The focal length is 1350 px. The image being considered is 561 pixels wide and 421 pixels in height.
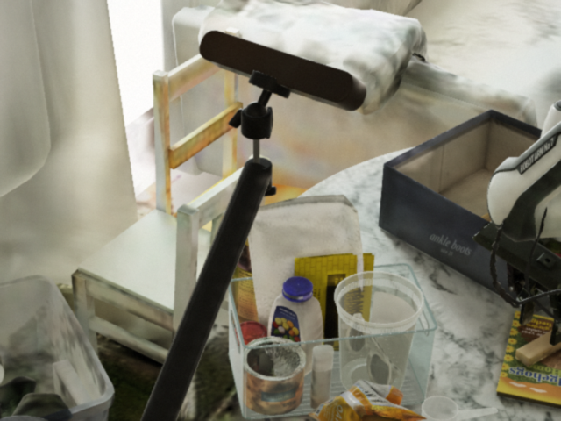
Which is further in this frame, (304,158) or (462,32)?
(462,32)

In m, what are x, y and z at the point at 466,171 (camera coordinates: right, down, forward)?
(0.311, -0.065, 2.244)

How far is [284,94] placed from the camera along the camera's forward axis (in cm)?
125.3

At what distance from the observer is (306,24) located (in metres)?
2.985

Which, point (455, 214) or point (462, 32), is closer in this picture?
point (455, 214)

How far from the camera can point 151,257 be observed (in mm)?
2834

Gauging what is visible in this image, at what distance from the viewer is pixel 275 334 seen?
70.40 inches

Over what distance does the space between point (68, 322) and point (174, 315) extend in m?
0.267

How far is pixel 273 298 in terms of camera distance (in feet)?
5.913

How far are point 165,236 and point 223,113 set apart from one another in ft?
1.077

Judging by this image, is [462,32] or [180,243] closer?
[180,243]

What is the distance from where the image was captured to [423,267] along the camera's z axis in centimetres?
203.5

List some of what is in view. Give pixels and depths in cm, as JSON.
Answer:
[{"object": "large clear cup", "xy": [382, 293], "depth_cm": 179.1}, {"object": "wooden block", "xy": [532, 356], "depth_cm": 182.6}]

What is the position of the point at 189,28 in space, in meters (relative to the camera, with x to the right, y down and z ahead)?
(-0.217, -0.435, 3.213)

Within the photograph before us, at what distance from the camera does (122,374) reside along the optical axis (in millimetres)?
2931

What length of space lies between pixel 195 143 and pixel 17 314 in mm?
536

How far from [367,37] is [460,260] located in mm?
1041

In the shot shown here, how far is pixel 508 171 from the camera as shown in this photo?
157.1 centimetres
